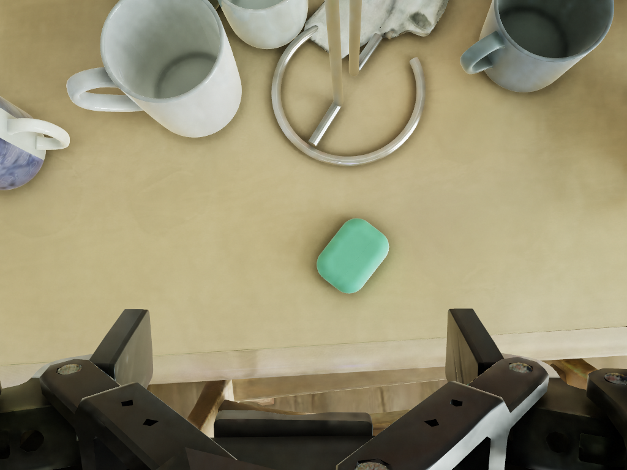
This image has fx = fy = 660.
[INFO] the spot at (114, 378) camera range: 15.3 centimeters.
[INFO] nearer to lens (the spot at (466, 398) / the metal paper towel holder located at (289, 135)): The spot at (466, 398).
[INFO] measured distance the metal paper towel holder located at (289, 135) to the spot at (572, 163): 24.5 centimeters.
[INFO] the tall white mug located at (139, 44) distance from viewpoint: 52.8 centimeters.
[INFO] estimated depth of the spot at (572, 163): 56.9 centimeters.
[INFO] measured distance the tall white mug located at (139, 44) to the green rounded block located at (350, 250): 23.8 centimeters.
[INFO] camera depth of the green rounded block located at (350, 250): 54.7 centimeters.
